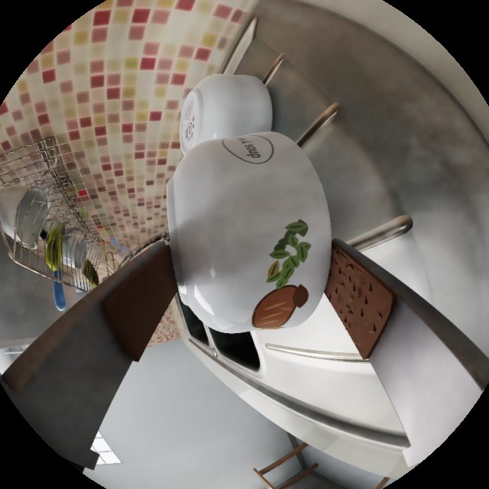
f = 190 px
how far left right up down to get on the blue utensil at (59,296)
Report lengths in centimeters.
36.4 to the left, then 13.7 down
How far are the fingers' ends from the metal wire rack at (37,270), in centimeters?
31.9
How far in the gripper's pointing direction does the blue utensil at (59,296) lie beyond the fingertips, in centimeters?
11.5
